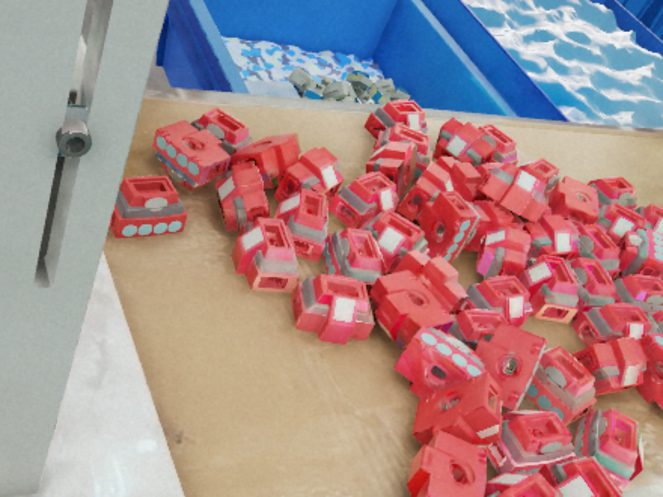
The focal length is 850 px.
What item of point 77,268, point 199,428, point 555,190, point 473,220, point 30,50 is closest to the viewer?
point 30,50

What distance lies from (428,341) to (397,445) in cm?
6.5

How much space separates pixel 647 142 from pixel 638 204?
14.8cm

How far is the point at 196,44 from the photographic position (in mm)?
1104

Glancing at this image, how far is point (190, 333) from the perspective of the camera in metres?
0.496

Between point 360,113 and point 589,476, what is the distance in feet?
1.297

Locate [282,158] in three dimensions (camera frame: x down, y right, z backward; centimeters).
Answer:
(-6.4, -3.5, -61.1)

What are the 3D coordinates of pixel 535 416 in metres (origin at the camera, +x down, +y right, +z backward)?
(0.099, 0.119, -0.505)

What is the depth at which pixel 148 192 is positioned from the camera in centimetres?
54.5

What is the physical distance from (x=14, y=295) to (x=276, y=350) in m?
0.252

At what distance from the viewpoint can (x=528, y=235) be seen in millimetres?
640

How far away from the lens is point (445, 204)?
0.619 m

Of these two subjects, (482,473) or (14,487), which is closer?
(14,487)

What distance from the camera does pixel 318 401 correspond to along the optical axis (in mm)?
493

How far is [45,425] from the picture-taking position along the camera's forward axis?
0.332 m

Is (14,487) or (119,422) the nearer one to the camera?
(14,487)

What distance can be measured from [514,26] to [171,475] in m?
1.145

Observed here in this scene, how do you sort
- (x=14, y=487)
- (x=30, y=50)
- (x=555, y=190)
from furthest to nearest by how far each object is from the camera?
1. (x=555, y=190)
2. (x=14, y=487)
3. (x=30, y=50)

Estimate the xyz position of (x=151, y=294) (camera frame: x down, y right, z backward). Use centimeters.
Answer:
(2.8, -10.9, -50.9)

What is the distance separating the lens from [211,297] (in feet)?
1.726

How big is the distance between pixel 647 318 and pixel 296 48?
33.75 inches

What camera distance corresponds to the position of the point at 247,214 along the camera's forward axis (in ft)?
1.847

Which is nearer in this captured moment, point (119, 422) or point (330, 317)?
point (119, 422)
